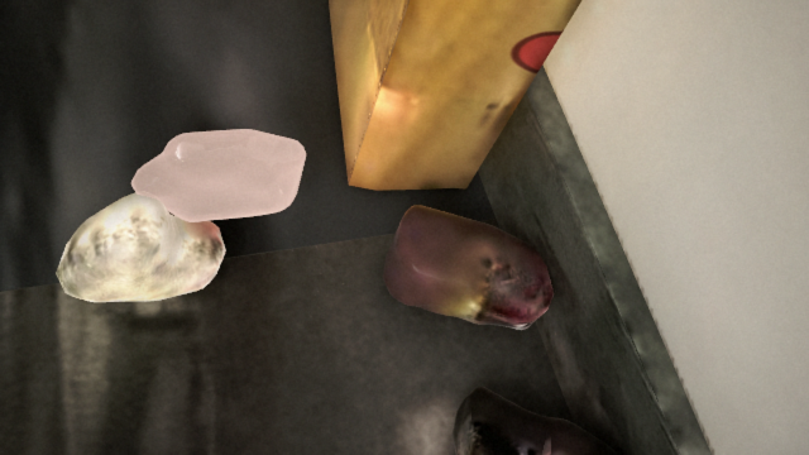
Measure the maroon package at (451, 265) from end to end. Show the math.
Real size ≈ 10.7 cm
Edges: (389, 248), (553, 293)
Size in the image = √((553 - 389)² + (293 - 248)²) = 170 px
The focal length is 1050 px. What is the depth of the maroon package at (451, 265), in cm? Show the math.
Distance = focal length × real size / size in the image = 1050 × 10.7 / 170 = 66.1 cm
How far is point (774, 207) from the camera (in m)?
0.505
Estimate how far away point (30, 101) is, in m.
0.689
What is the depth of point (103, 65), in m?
0.717
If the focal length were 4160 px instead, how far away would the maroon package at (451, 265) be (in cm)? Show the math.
Distance = focal length × real size / size in the image = 4160 × 10.7 / 170 = 261.8 cm
